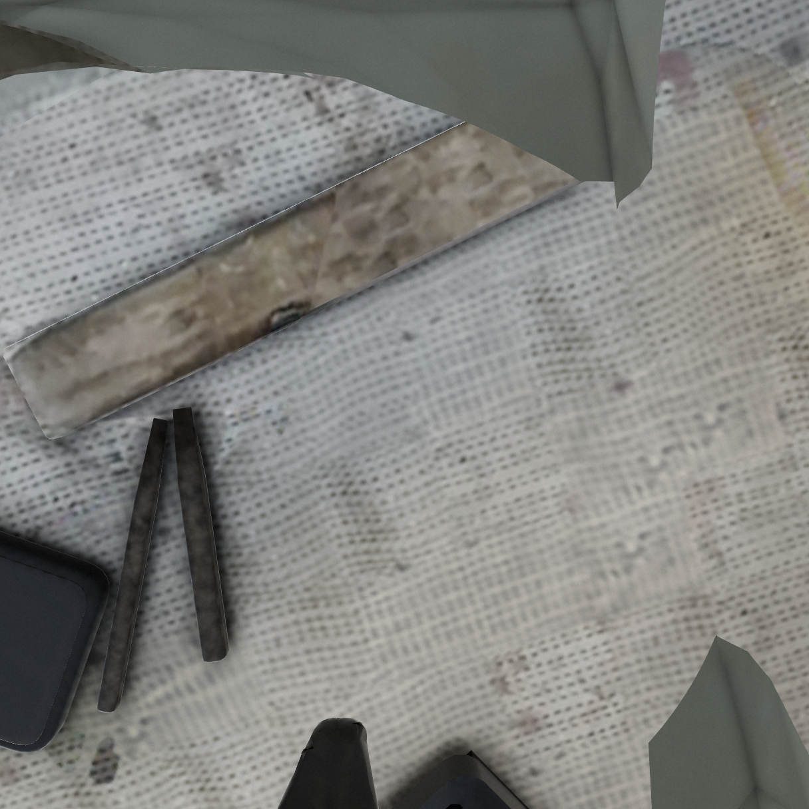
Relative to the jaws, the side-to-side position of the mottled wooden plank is 0.7 inches to the left.
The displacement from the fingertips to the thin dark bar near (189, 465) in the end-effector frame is 2.5 inches to the left, 0.0 inches up and 4.2 inches forward.
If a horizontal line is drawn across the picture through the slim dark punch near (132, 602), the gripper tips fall below it.
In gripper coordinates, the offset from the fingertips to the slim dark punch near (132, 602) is 3.3 inches to the left, 1.9 inches down and 3.7 inches forward.
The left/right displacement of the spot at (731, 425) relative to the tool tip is 5.6 inches to the right.
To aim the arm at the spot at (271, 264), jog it 1.2 inches to the left and 2.8 inches up.
